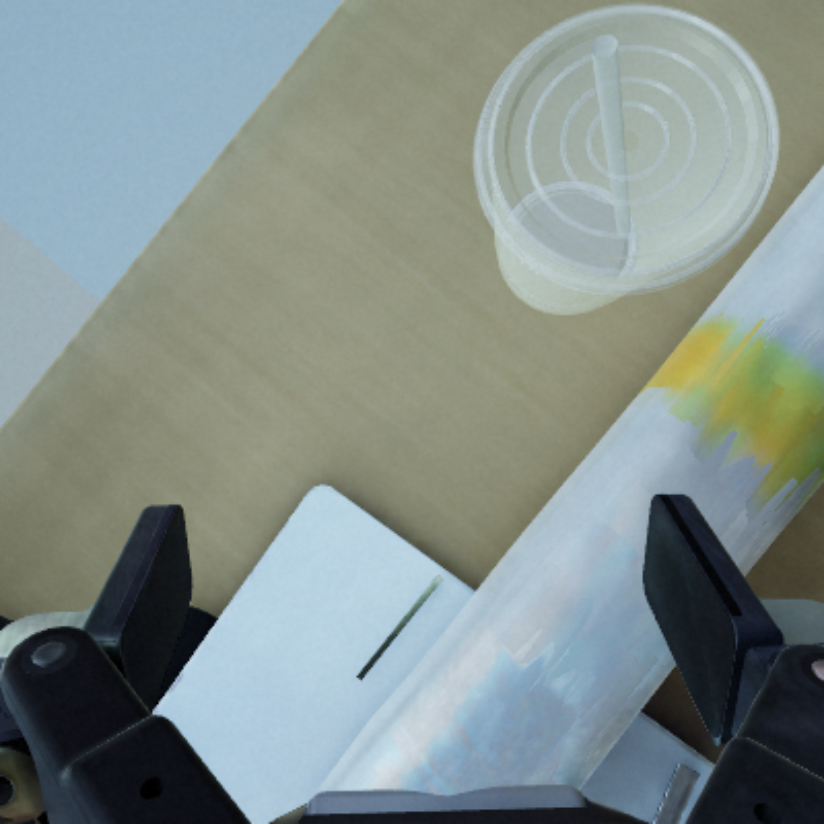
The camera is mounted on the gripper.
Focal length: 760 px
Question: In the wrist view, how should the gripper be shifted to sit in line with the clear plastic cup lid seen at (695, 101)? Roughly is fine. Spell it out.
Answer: four inches right and three inches up

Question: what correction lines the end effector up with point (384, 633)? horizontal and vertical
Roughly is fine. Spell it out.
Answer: zero inches left and six inches down

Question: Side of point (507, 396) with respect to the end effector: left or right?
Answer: right

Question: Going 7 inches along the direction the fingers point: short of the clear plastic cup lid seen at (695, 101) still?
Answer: no

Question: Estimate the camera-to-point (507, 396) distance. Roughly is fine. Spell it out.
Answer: fourteen inches

